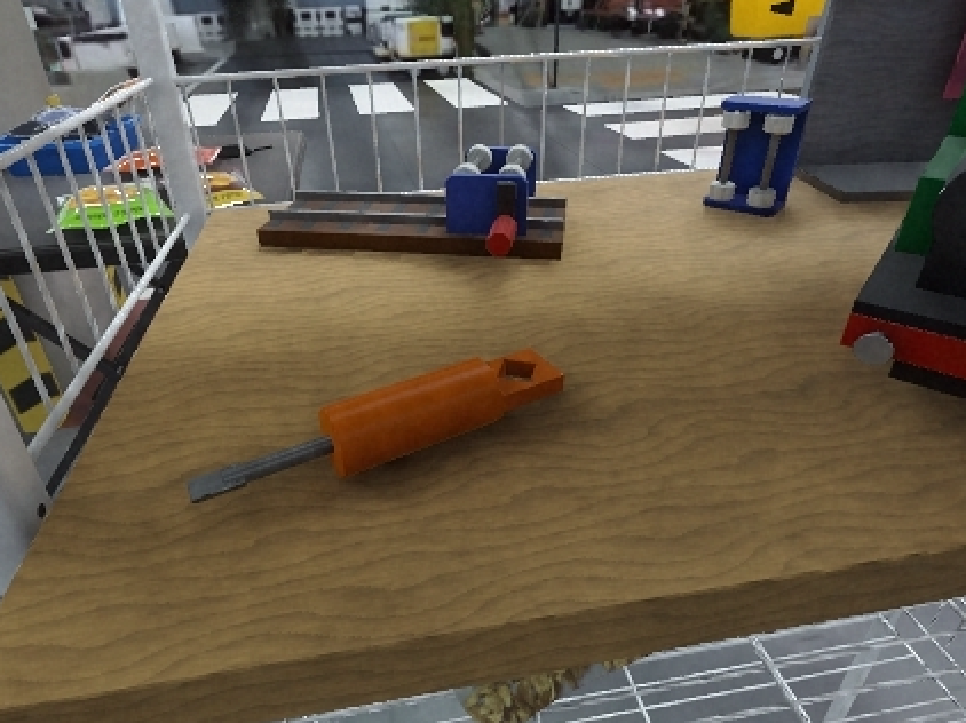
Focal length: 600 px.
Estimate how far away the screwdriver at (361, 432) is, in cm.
16.3
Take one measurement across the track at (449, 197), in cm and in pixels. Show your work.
True span ≈ 15.2 cm
Edge pixels: (295, 191), (567, 203)
Apparent span = √((567 - 295)² + (203 - 191)²) = 272 px
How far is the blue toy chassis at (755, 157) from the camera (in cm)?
29.5
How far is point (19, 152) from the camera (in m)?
0.187
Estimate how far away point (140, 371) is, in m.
0.212
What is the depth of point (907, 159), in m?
0.378
